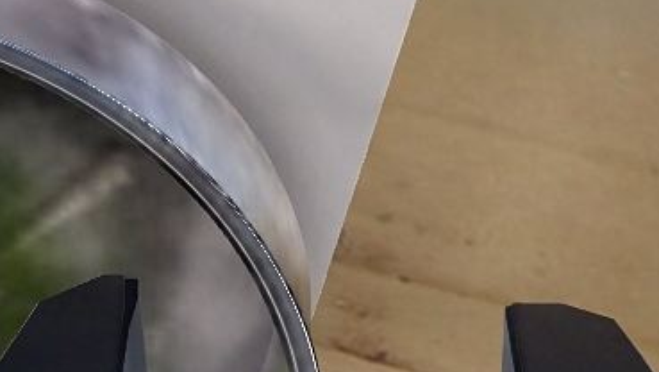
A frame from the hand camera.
Q1. Depth to point (2,274), please. Report lengths in millimetres.
A1. 204 mm

Q2. does point (195,267) sit further than 80 mm away from the lens
Yes or no?
A2. yes

Q3. Compute the depth of point (25,54) in camera coordinates. Report lengths in millimetres.
A3. 154 mm

Q4. In this picture, how far from the camera is point (279,224) in millimetres?
A4. 182 mm

Q5. Next, the distance between point (2,274) and point (66,321). Report lengths in millimetres.
A5. 29 mm

Q6. What's the depth of point (66,321) in this frame in millimetres?
A6. 178 mm

Q7. Point (154,156) and point (109,317): distance in millimetres?
A7. 27 mm

Q8. How far apart, point to point, are point (279,224) and point (25,54) in millimetres?
A8. 40 mm

